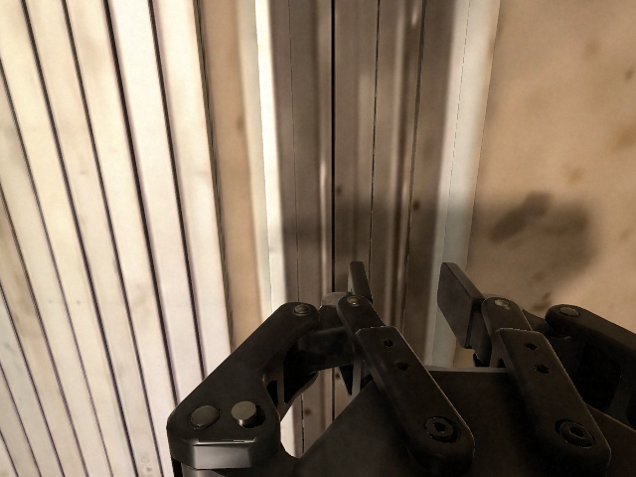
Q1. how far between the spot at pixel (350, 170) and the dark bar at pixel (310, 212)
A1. roughly 3 centimetres

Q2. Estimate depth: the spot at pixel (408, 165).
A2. roughly 21 centimetres

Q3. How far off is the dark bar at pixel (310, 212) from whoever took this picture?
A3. roughly 22 centimetres

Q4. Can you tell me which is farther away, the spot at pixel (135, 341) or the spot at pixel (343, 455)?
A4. the spot at pixel (135, 341)

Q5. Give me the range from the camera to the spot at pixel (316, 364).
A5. roughly 12 centimetres

